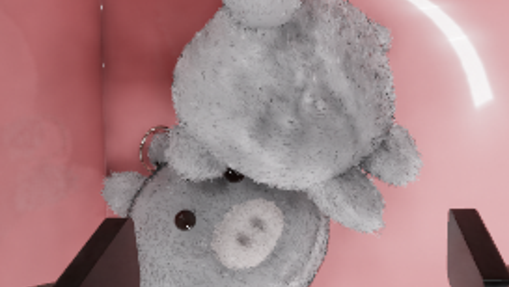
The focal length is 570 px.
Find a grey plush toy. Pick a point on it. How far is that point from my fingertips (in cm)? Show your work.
Where the fingertips would meet: pixel (297, 229), depth ≈ 17.0 cm
Grey plush toy: pixel (314, 123), depth ≈ 21.8 cm
Ahead = object depth − fingertip depth = 21.8 − 17.0 = 4.8 cm
Right of the fingertips ≈ 0.6 cm
Down from the fingertips ≈ -3.1 cm
Straight-line distance = √(ahead² + right² + down²) = √(4.8² + 0.6² + (-3.1)²) = 5.7 cm
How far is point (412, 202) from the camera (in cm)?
31.1
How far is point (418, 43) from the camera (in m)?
0.286
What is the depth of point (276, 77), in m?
0.212
